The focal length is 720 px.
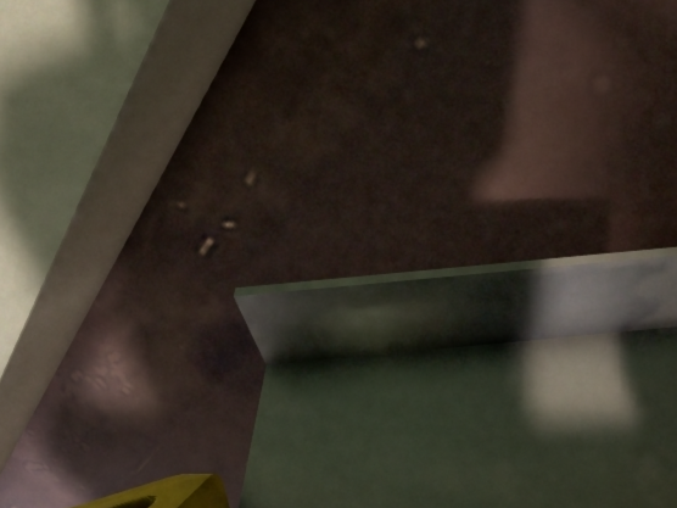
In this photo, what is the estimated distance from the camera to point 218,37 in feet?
0.468

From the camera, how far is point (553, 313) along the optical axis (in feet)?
0.347

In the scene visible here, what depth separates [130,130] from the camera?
0.137 metres

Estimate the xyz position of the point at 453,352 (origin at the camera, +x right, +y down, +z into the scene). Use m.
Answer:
(0.018, 0.016, 0.112)

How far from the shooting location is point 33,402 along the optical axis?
249 millimetres

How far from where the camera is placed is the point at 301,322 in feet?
0.354

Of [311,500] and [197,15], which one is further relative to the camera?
[197,15]

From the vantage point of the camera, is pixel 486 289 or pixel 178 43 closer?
pixel 486 289

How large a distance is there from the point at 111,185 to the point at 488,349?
0.084 metres

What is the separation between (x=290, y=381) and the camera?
0.114 metres

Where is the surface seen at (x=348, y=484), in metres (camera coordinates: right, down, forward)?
(0.002, 0.033, 0.102)

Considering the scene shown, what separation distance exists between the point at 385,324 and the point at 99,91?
0.199ft

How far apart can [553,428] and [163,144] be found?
0.342ft

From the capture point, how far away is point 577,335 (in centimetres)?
11.0

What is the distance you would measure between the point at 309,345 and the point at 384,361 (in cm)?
1.2

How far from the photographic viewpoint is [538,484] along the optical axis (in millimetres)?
96

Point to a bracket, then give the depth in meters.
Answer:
(465, 496), 0.097 meters
